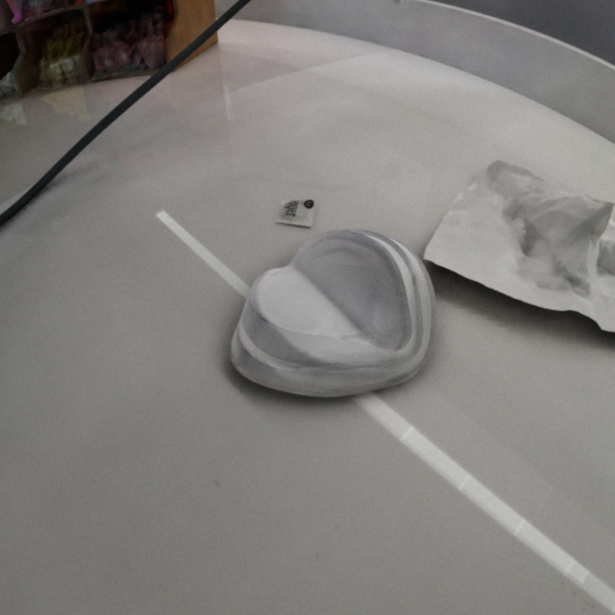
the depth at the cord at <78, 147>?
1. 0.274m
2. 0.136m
1
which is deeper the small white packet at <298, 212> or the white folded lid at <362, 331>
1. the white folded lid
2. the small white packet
2
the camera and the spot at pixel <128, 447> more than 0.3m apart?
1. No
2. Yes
1
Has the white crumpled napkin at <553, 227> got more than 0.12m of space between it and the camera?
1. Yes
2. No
1
